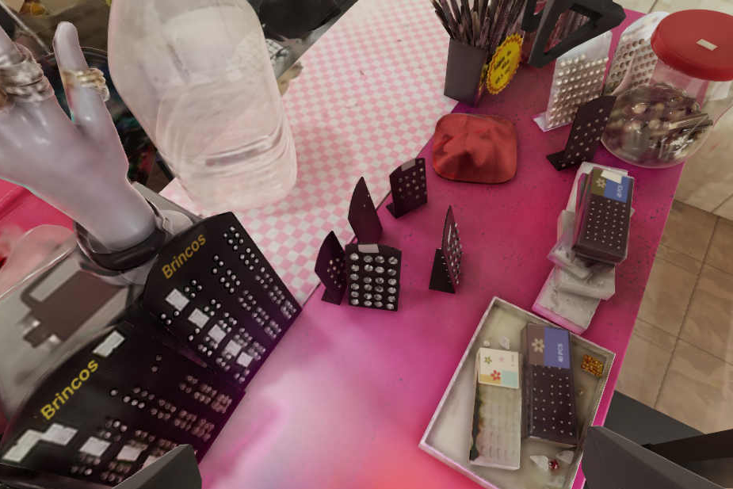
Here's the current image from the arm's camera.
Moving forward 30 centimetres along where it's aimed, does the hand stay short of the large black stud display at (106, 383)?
no
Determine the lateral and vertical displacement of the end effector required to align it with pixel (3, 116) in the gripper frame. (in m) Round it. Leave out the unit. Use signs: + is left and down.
[0.21, -0.08]
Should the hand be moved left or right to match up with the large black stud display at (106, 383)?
left
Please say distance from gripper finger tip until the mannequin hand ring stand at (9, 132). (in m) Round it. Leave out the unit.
0.28
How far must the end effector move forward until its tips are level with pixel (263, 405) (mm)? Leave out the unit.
287
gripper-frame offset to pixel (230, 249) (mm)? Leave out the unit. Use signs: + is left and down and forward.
[137, 35, 286]
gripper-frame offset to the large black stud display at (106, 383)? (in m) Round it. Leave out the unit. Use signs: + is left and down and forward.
[0.21, 0.11, 0.18]
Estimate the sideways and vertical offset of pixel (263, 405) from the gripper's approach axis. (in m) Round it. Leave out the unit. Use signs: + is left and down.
[0.13, 0.22]
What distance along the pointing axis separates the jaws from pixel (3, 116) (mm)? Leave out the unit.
164
